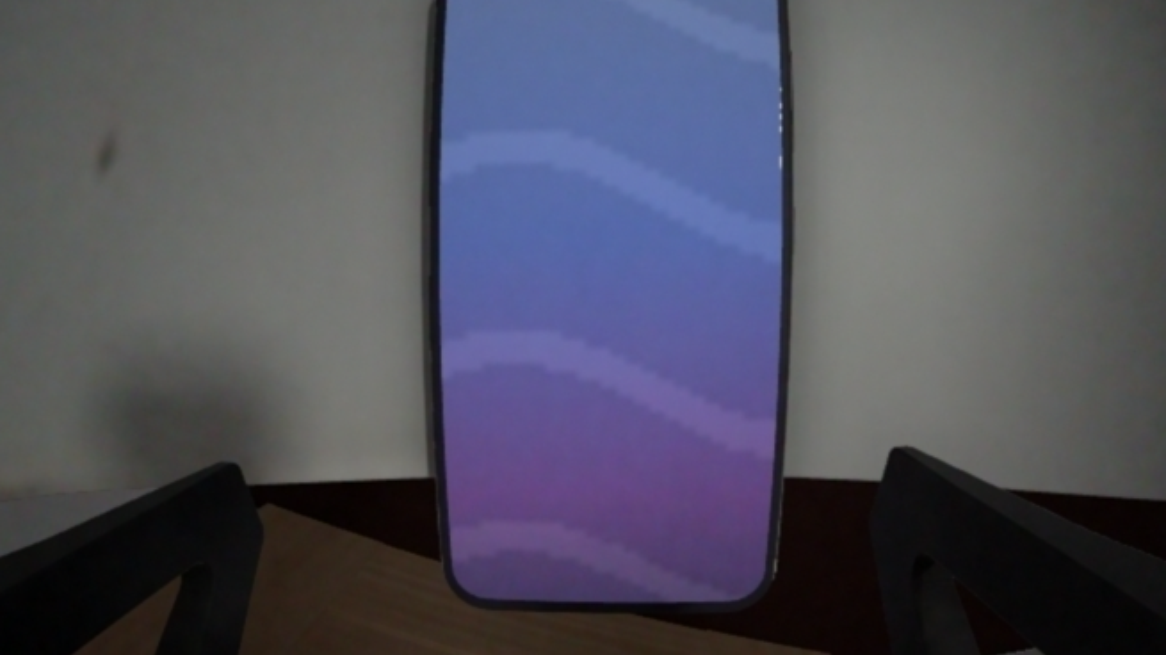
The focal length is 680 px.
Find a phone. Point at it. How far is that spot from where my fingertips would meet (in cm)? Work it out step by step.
Where the fingertips would meet: pixel (552, 498), depth ≈ 8.8 cm
Phone: pixel (648, 129), depth ≈ 11.9 cm
Forward = object depth − fingertip depth = 11.9 − 8.8 = 3.1 cm
Right of the fingertips ≈ 1.5 cm
Down from the fingertips ≈ -6.2 cm
Straight-line distance = √(forward² + right² + down²) = √(3.1² + 1.5² + (-6.2)²) = 7.1 cm
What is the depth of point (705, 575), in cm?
13.3
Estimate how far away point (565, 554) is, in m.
0.132
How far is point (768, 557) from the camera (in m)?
0.133
